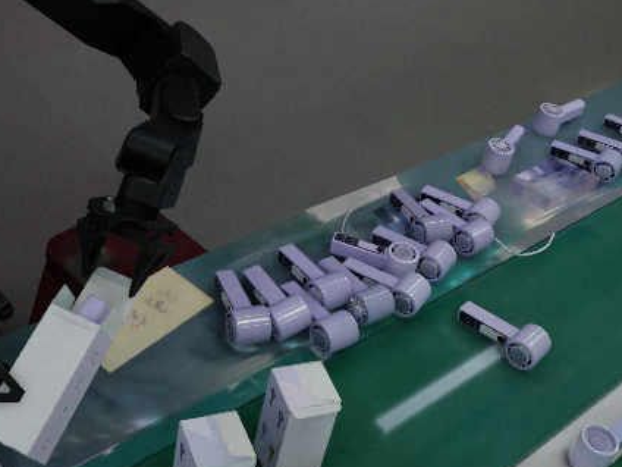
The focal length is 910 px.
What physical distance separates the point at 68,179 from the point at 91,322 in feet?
5.978

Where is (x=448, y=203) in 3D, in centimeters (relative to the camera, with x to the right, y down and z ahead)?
(26.6, -5.9, 177.7)

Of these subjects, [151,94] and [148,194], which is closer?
[148,194]

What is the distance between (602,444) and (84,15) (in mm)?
969

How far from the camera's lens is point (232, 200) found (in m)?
2.899

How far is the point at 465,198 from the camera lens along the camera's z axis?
185.4cm

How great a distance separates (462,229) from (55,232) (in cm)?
139.4

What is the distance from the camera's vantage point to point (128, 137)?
1.114 m

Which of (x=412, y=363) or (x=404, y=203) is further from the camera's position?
(x=404, y=203)

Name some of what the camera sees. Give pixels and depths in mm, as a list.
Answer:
- white carton (57, 384): 1064 mm
- fan (476, 241): 1678 mm

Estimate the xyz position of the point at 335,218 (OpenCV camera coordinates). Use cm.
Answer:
(4.6, -3.0, 172.9)

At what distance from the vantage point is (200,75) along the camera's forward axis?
4.187ft

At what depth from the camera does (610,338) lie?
162.5 cm

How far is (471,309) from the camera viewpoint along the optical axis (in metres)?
1.570

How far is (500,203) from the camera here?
1.865m

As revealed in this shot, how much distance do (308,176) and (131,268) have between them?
1.214 m

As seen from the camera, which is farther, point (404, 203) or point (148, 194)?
point (404, 203)

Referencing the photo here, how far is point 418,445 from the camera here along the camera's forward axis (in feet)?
4.495
